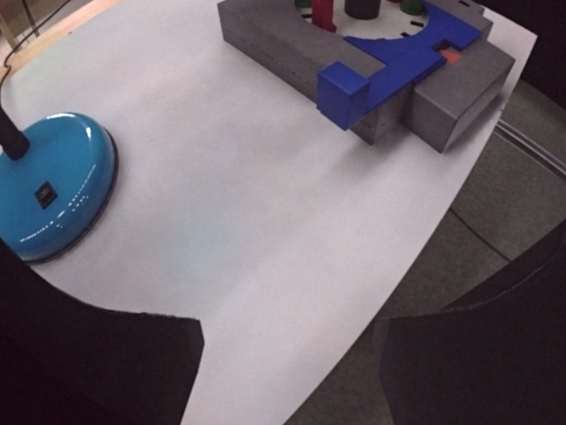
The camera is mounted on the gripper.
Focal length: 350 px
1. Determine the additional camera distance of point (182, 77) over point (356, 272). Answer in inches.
About 3.7 in
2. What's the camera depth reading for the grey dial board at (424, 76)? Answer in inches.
About 8.8 in
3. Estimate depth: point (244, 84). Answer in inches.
About 11.5 in
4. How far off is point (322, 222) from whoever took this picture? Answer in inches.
About 8.9 in
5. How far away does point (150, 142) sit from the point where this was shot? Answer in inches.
About 10.4 in
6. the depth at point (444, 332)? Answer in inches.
About 2.4 in
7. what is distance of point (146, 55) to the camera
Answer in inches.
About 12.8 in
